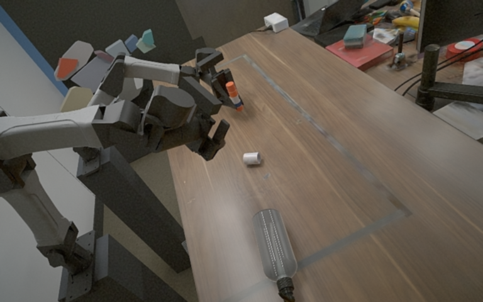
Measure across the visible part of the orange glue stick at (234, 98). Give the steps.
True size ≈ 7.6 cm
Edges: (232, 91), (240, 111)
Size in pixels = sqrt((240 - 232)^2 + (111 - 91)^2) = 22 px
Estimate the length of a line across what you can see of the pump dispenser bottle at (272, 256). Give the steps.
True size ≈ 6.8 cm
Edges: (260, 260), (293, 252)
Size in pixels = sqrt((293 - 260)^2 + (260 - 252)^2) = 34 px
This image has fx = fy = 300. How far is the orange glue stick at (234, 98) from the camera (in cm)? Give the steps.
Depth = focal length * true size / size in pixels = 300 * 7.6 / 22 = 103.6 cm
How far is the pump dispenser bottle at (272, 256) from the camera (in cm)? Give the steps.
Depth = focal length * true size / size in pixels = 300 * 6.8 / 34 = 60.0 cm
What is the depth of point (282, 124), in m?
0.978
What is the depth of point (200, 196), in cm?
86.9
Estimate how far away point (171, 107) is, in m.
0.503
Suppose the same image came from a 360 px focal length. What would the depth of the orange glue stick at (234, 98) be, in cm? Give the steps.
Depth = focal length * true size / size in pixels = 360 * 7.6 / 22 = 124.4 cm
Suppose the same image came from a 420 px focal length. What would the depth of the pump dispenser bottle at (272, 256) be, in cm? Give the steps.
Depth = focal length * true size / size in pixels = 420 * 6.8 / 34 = 84.0 cm
